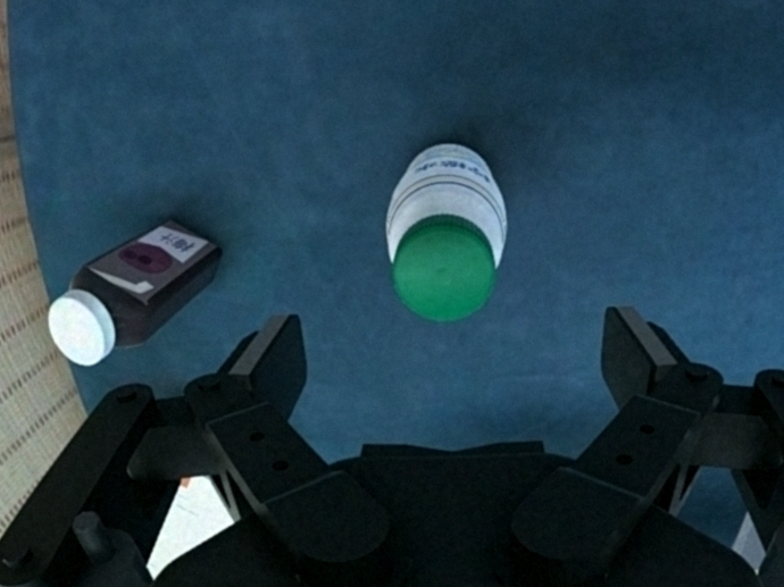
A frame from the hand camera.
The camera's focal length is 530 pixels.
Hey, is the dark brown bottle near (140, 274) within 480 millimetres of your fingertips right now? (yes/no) yes
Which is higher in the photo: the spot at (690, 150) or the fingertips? the spot at (690, 150)
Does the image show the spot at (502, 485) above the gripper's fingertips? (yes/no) no
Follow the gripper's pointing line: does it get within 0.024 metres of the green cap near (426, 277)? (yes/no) yes
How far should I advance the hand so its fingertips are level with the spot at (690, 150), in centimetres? 24.9 centimetres
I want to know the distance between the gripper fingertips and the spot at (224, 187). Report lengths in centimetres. 30.9 centimetres
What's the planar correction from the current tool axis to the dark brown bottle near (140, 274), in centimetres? left by 20.5 centimetres, then down by 3.8 centimetres
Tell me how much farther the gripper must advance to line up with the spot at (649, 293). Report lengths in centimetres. 25.0 centimetres
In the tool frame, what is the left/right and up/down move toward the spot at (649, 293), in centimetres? right by 16.3 centimetres, then down by 8.6 centimetres
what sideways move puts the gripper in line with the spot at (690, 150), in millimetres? right by 185 millimetres
